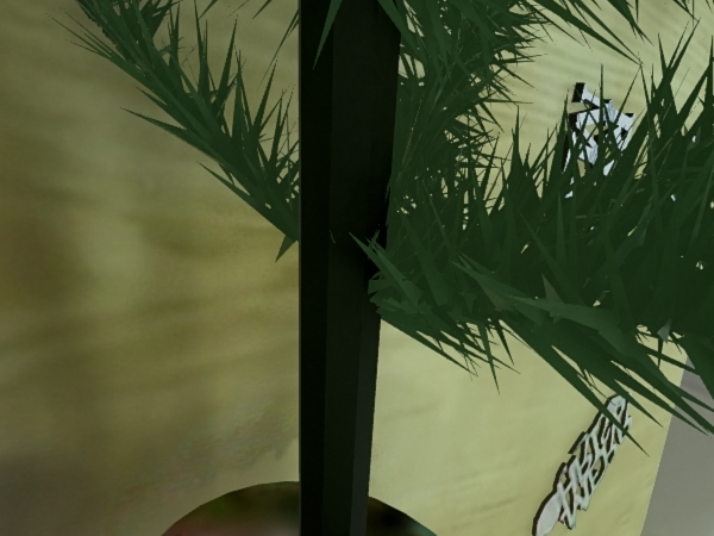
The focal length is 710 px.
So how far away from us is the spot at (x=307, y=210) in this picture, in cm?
The depth of the spot at (x=307, y=210) is 8.8 centimetres.
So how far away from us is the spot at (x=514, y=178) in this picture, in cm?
The depth of the spot at (x=514, y=178) is 10.1 centimetres.
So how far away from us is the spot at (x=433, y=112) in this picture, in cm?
The depth of the spot at (x=433, y=112) is 13.3 centimetres.
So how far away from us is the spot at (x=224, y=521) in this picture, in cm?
The depth of the spot at (x=224, y=521) is 14.7 centimetres.
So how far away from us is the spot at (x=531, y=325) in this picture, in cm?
The depth of the spot at (x=531, y=325) is 7.4 centimetres.
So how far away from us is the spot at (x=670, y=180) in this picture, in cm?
The depth of the spot at (x=670, y=180) is 10.3 centimetres.
